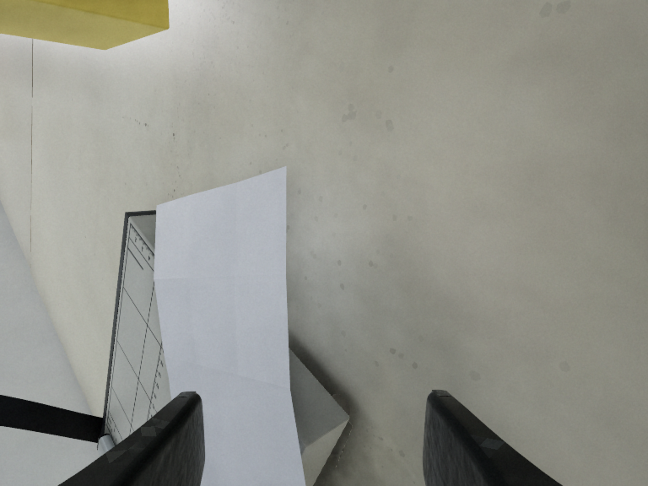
Prompt: Identify the one closer to the camera: the surface at (530, 60) or the surface at (423, 322).
Response: The surface at (530, 60).

Prompt: How far away from the viewer does the surface at (295, 315) sit (m)?
Response: 0.207 meters.

Prompt: How far does the surface at (459, 172) lie from the point of view of this shot (m)?
Response: 0.138 meters.

Prompt: Depth estimate for the surface at (353, 118), please. Use m.
Response: 0.167 meters.

